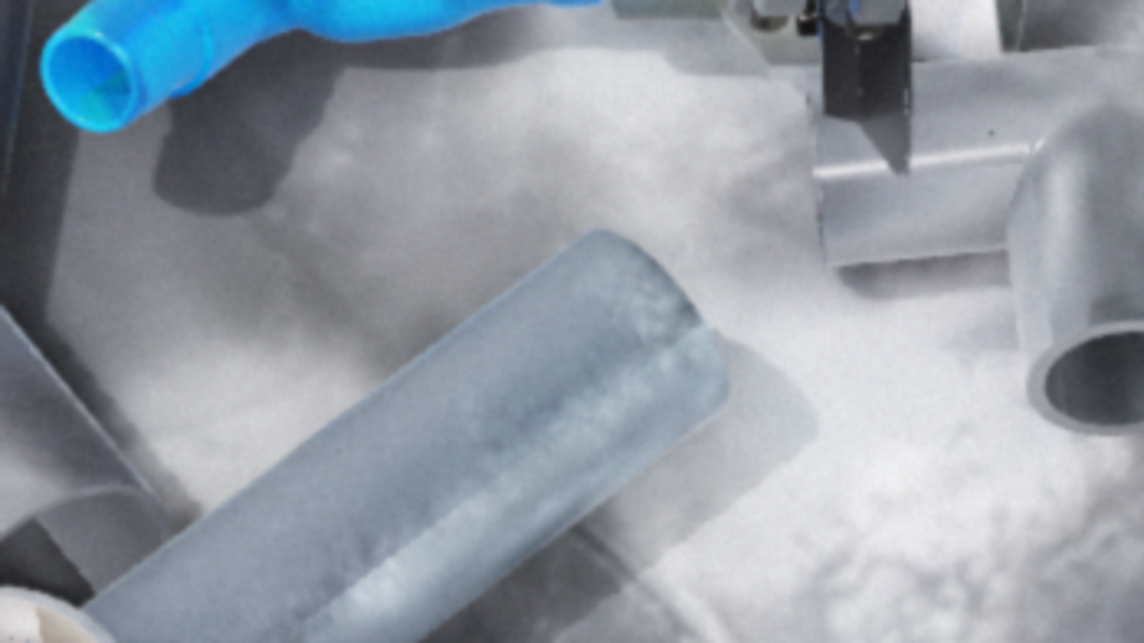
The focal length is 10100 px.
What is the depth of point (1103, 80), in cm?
144.7
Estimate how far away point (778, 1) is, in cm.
129.9
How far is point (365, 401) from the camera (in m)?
1.414
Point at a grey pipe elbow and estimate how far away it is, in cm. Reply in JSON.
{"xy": [1109, 296], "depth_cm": 142.5}
